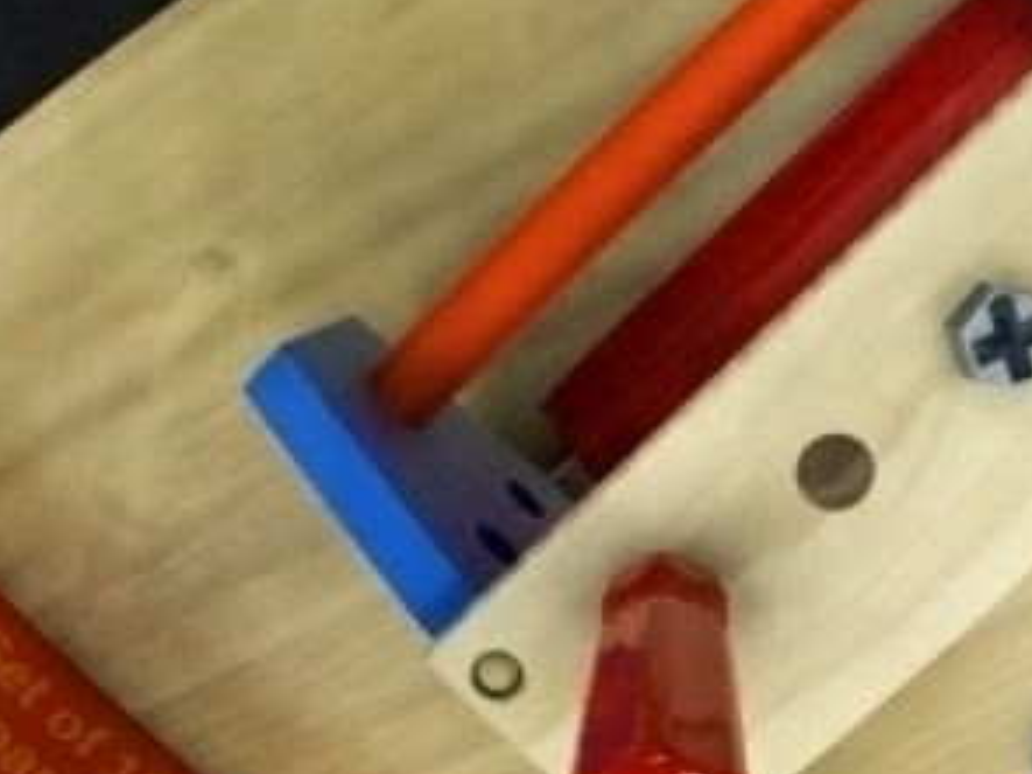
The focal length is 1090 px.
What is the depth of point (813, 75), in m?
0.302
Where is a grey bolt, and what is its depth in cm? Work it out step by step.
Pixel: (1026, 341)
Edges: (994, 384), (1010, 287)
Size in the image = sqrt((1010 - 994)^2 + (384 - 287)^2) = 98 px
Real size: about 1.7 cm
Distance = focal length * real size / size in the image = 1090 * 1.7 / 98 = 18.9 cm
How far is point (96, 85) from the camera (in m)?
0.305
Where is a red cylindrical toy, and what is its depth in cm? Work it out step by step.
Pixel: (655, 660)
Edges: (578, 728), (745, 728)
Size in the image = 745 - 578 = 167 px
Real size: about 2.3 cm
Distance = focal length * real size / size in the image = 1090 * 2.3 / 167 = 15.0 cm
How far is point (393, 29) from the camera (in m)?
0.302
